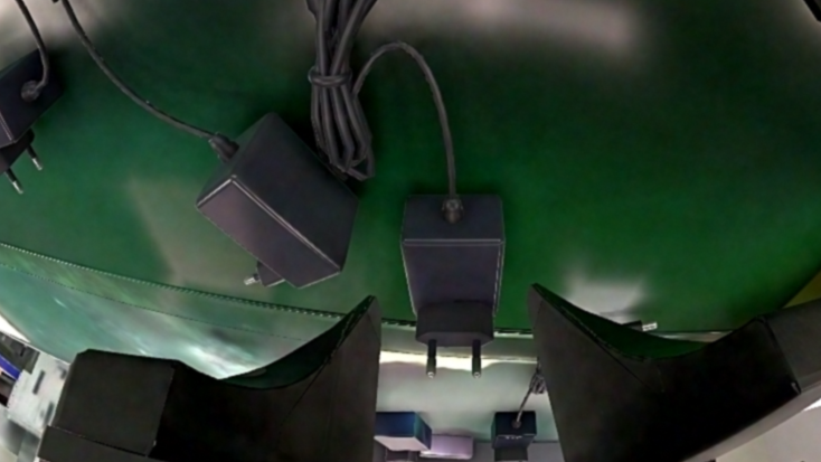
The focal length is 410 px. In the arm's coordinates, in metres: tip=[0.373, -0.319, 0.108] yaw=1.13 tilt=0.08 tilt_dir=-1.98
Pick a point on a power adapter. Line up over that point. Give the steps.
Power adapter: at (9, 101)
Going straight down, the gripper lands at: (452, 257)
Offset right in the picture: about -0.176 m
Offset up in the picture: about 0.092 m
Picture right, in the arm's axes = (cos(yaw), sin(yaw)) = (cos(1.13), sin(1.13)) = (0.427, 0.904)
Picture up, in the arm's axes = (-sin(yaw), cos(yaw)) = (-0.904, 0.427)
Move = offset right * picture right + offset up * picture up = -0.176 * (0.427, 0.904) + 0.092 * (-0.904, 0.427) = (-0.158, -0.120) m
New position = tip + move = (0.373, -0.319) + (-0.158, -0.120) = (0.215, -0.439) m
Distance to move = sqrt((-0.158)^2 + (-0.120)^2) = 0.198 m
Lined up to begin with (within 0.02 m)? 0.198 >= 0.02, so no
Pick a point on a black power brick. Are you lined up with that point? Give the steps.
Black power brick: at (415, 437)
Going straight down, the gripper lands at: (452, 257)
Offset right in the picture: about -0.043 m
Offset up in the picture: about -0.271 m
Picture right, in the arm's axes = (cos(yaw), sin(yaw)) = (cos(1.13), sin(1.13)) = (0.427, 0.904)
Picture up, in the arm's axes = (-sin(yaw), cos(yaw)) = (-0.904, 0.427)
Move = offset right * picture right + offset up * picture up = -0.043 * (0.427, 0.904) + (-0.271) * (-0.904, 0.427) = (0.227, -0.155) m
New position = tip + move = (0.373, -0.319) + (0.227, -0.155) = (0.600, -0.474) m
Distance to move = sqrt(0.227^2 + (-0.155)^2) = 0.275 m
Lined up (within 0.02 m)? 0.275 >= 0.02, so no
